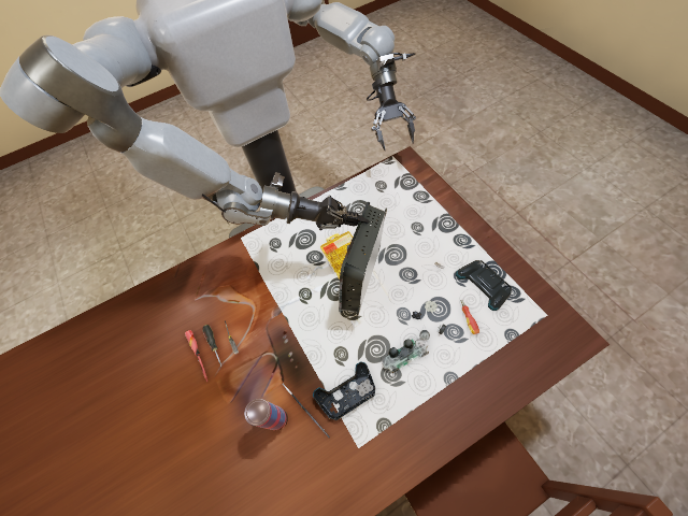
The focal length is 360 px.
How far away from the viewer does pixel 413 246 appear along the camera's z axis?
1.10m

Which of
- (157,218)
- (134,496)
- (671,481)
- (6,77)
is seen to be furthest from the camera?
(157,218)

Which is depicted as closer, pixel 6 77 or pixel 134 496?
pixel 6 77

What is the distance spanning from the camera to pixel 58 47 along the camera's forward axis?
0.48 m

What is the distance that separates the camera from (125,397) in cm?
94.8

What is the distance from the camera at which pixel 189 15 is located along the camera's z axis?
73.5cm

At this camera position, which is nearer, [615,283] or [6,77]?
[6,77]

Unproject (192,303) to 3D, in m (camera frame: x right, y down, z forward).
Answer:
(-0.450, 0.136, 1.064)

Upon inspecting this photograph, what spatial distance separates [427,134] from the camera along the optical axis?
7.922 feet

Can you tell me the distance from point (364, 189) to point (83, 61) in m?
0.84

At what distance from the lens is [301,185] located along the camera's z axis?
2285mm

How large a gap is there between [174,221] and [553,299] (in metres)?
2.07

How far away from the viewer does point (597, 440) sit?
150.0 centimetres

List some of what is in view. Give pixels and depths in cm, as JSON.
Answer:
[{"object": "black controller back shell", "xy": [482, 280], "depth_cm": 101.6}, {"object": "controller circuit board", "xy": [393, 357], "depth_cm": 93.0}, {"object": "black plastic basket", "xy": [368, 240], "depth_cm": 84.8}, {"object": "spray can", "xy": [262, 414], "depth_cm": 74.1}]

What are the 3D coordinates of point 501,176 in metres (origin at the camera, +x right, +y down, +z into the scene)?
(0.969, -0.499, 2.199)

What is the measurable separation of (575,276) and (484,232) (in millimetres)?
1085

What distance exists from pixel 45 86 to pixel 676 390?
90.55 inches

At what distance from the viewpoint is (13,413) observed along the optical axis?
95.0 cm
